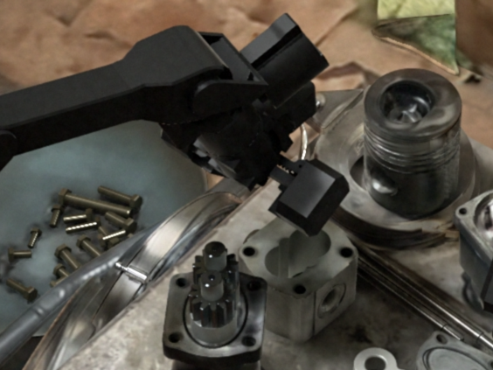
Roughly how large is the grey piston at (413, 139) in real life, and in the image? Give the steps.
True size: about 14.9 cm
Edge pixels: (413, 68), (413, 214)
Size in the image = 214 - 68 = 146 px
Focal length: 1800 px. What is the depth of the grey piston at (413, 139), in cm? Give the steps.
Distance from the camera = focal length * true size / size in the image = 1800 * 14.9 / 146 = 183.7 cm
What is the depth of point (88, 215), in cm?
230.3
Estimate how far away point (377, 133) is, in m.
1.75
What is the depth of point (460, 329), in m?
1.78
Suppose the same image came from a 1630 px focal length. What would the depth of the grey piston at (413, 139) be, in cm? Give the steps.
Distance from the camera = focal length * true size / size in the image = 1630 * 14.9 / 146 = 166.3 cm
